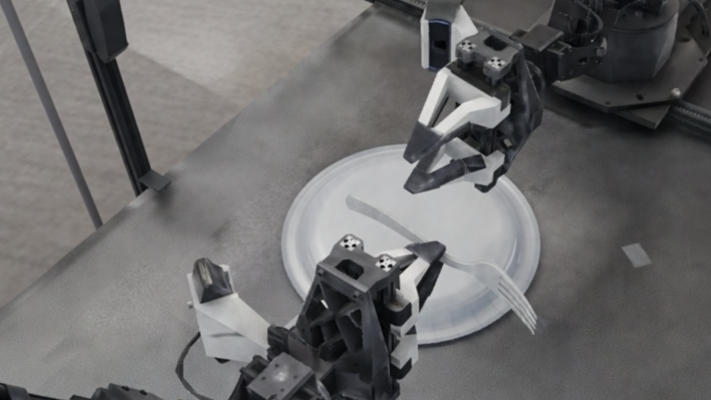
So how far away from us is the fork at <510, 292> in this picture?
0.600 meters
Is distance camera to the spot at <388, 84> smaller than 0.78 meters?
No
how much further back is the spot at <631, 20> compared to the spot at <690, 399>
0.198 meters
